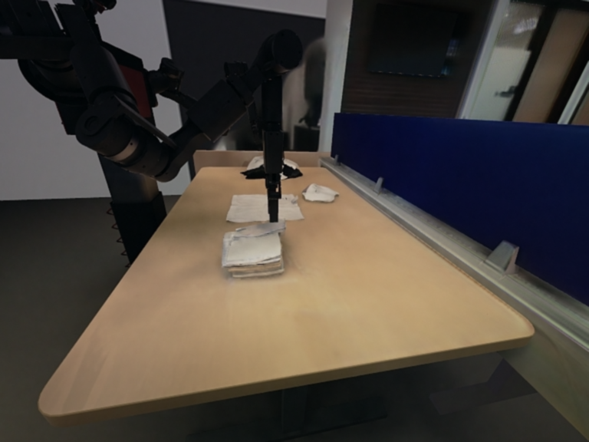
Estimate depth: the flat white towel at column 237, row 214.

about 36.9 in

Which is closer to the camera if you compare the spot at pixel column 577, row 345 and the crumpled white cloth at column 319, row 191?

the spot at pixel column 577, row 345

How far away does the spot at pixel column 568, row 376 sit from the point where this was shot?

about 17.5 in

What's the camera depth reading for the spot at pixel column 209, row 290?

about 21.5 in

Distance of the spot at pixel column 293, row 424 from the lens?

about 33.4 in

Tell me the distance from the camera to the spot at pixel column 155, row 420.

about 36.0 in

Estimate the distance between the camera and the spot at pixel column 473, row 333.

about 18.4 in

